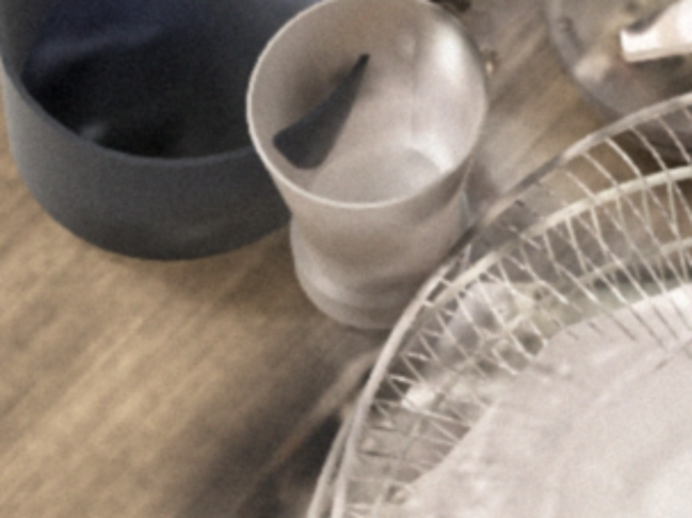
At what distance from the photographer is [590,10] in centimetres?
158.9

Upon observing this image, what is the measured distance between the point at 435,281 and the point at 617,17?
0.176 meters

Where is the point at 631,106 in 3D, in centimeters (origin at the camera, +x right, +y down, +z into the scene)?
(14.3, -7.7, 156.3)

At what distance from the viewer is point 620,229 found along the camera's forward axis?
1.542 m

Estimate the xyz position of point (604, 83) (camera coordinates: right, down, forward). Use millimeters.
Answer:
(130, -89, 1571)

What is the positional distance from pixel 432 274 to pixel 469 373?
7.9 centimetres

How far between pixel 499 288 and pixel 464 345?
1.40 inches

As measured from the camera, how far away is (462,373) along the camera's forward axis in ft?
5.078

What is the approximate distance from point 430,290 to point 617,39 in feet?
0.554

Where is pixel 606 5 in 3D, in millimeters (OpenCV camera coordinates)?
(133, -129, 1588)

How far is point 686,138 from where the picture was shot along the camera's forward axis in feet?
5.091

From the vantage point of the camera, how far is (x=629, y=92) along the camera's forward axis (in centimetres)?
156.6

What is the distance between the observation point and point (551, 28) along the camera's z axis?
158.9 centimetres

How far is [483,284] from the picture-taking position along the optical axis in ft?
5.247

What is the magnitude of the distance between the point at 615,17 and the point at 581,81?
0.129 feet

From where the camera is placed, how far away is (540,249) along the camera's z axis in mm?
1545

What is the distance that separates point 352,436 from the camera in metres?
1.516
